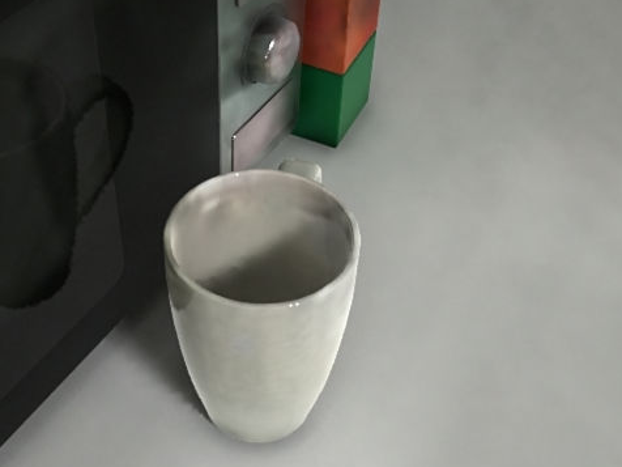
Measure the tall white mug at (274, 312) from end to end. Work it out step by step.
Actual span ≈ 10.7 cm
Endpoints: (241, 170), (301, 423)
Apparent span = √((301 − 241)² + (423 − 170)²) = 260 px
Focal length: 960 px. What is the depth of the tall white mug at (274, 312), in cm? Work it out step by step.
Depth = focal length × actual span ÷ apparent span = 960 × 10.7 ÷ 260 = 39.5 cm
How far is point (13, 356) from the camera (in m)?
0.362
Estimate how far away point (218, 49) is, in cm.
40.4
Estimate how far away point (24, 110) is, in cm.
30.8
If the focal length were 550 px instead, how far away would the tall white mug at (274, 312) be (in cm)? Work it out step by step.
Depth = focal length × actual span ÷ apparent span = 550 × 10.7 ÷ 260 = 22.6 cm
